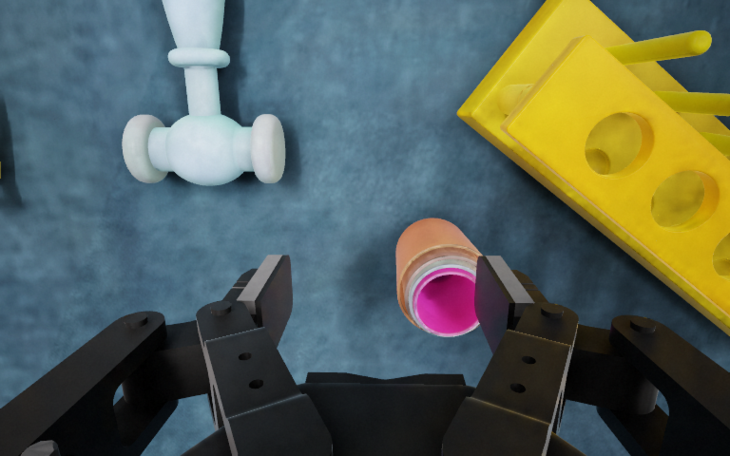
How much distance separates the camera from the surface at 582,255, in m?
0.252
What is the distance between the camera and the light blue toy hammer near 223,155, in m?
0.210
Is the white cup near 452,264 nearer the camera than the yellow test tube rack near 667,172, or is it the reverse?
yellow test tube rack
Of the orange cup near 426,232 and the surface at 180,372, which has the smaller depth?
surface at 180,372
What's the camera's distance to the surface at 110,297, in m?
0.274
